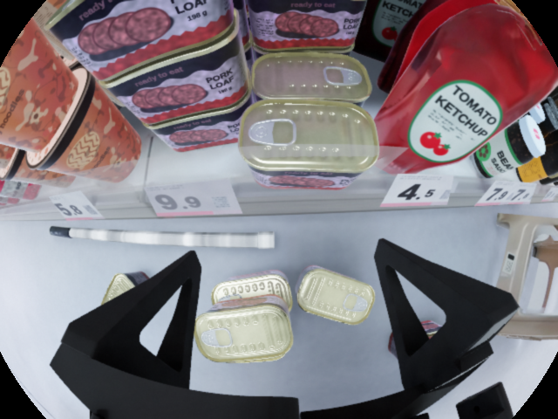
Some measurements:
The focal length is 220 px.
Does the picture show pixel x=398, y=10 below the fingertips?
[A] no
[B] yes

[A] no

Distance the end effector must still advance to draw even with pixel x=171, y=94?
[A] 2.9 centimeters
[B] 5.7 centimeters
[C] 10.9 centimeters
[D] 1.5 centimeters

[B] 5.7 centimeters

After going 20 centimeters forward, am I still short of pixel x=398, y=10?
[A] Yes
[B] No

[B] No

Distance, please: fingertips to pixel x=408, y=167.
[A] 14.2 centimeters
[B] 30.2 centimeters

[A] 14.2 centimeters

